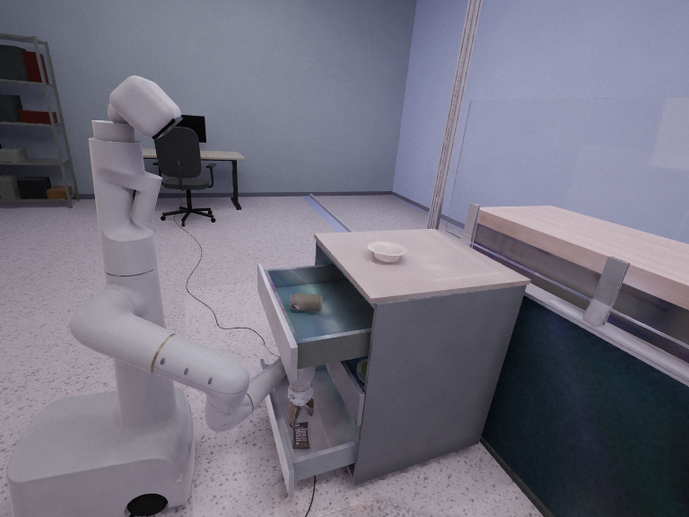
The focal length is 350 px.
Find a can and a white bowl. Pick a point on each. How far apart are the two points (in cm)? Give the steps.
Can: at (310, 300), depth ~ 133.3 cm
White bowl: at (388, 249), depth ~ 138.6 cm
Offset in the image plane ~ 35.7 cm
Depth offset = 138.6 - 133.3 = 5.3 cm
Distance = sqrt(offset in the image plane**2 + depth offset**2) = sqrt(35.7**2 + 5.3**2) = 36.1 cm
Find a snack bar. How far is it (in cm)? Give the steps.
Location: (303, 440)
Edges: (299, 422), (301, 448)
Size in pixels = sqrt((301 - 299)**2 + (448 - 422)**2) = 26 px
True size ~ 11.1 cm
Depth = focal length * true size / size in pixels = 350 * 11.1 / 26 = 149.4 cm
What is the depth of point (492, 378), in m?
1.406
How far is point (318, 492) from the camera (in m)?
1.363
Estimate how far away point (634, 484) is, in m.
1.060
